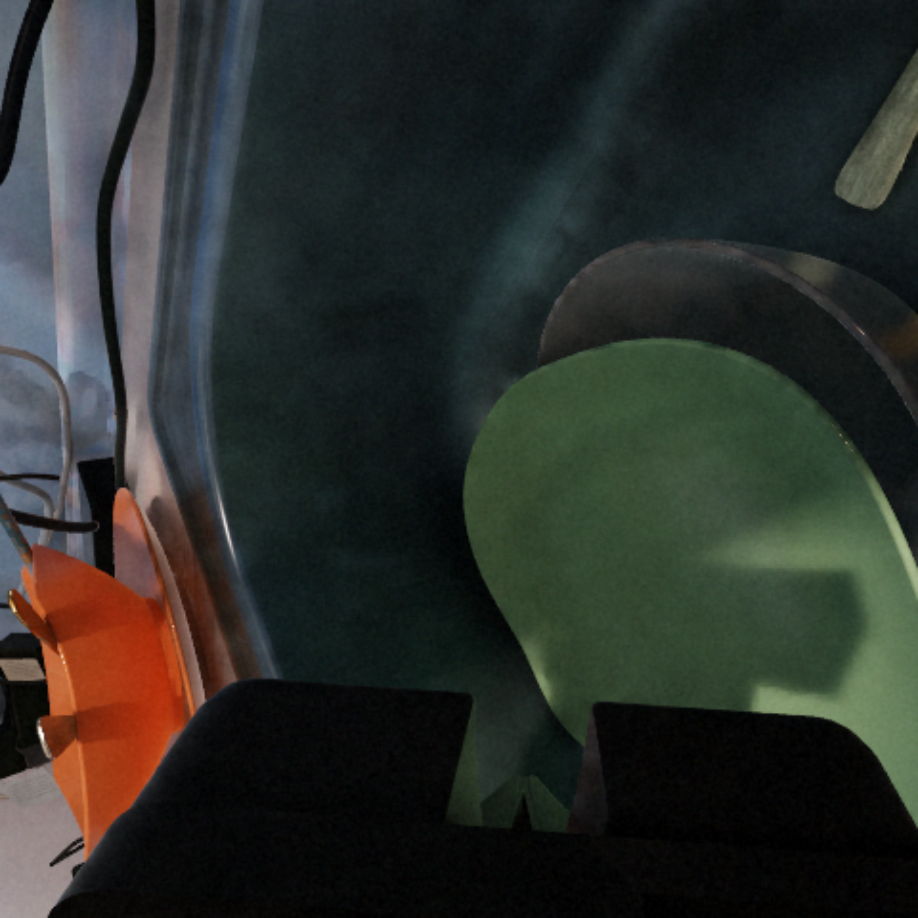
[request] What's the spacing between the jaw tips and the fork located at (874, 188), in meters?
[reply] 0.232 meters
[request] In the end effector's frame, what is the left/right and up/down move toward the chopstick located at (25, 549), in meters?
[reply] 0.296 meters left; 0.065 meters down
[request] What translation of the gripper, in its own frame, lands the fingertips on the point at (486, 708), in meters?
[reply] 0.025 meters left; 0.122 meters down; 0.147 meters forward
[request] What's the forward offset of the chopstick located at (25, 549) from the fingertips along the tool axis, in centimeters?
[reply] 19.7 centimeters
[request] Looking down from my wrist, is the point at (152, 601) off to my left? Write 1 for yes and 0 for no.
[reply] 1
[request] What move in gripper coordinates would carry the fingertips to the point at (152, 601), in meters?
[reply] 0.259 meters left; 0.127 meters down; 0.235 meters forward
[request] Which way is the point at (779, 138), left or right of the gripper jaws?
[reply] right
